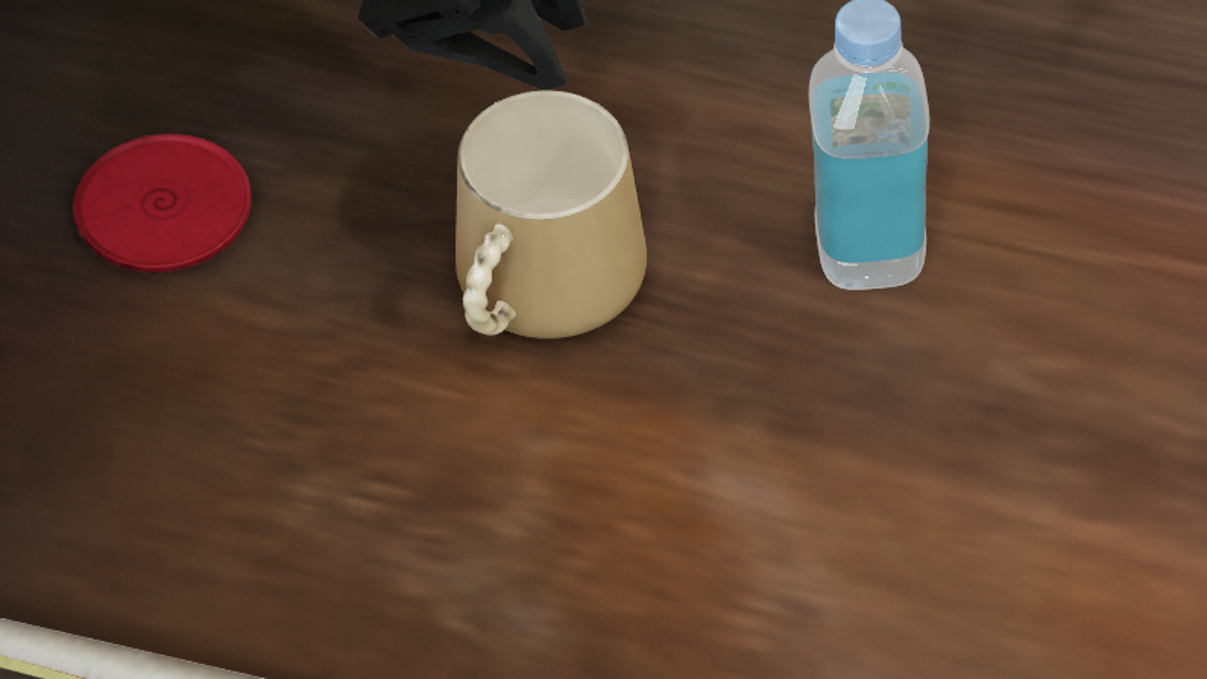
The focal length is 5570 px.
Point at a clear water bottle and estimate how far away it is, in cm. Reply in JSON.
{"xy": [888, 172], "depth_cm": 263.6}
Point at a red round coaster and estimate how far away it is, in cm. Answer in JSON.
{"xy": [125, 198], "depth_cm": 275.3}
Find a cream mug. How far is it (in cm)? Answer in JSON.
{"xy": [523, 240], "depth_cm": 264.1}
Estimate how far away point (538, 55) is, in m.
2.610
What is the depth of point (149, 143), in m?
2.777
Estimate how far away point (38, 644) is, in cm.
256.3
